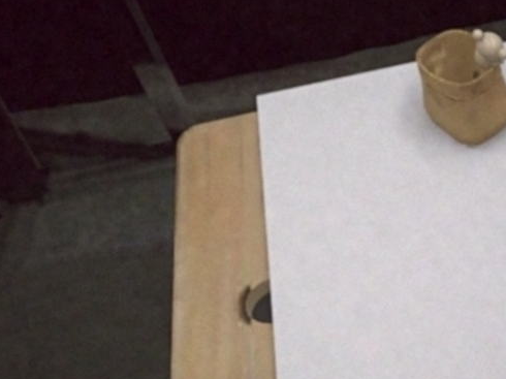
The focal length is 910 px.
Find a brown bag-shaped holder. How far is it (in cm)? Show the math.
Pixel: (448, 89)
Edges: (461, 31), (470, 144)
Apparent span = √((470 - 461)² + (144 - 31)²) = 113 px
Physical span ≈ 10.5 cm
Depth = focal length · physical span / apparent span = 910 · 10.5 / 113 = 84.6 cm
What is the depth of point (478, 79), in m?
0.795
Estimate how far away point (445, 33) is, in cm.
84.2
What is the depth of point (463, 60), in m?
0.864
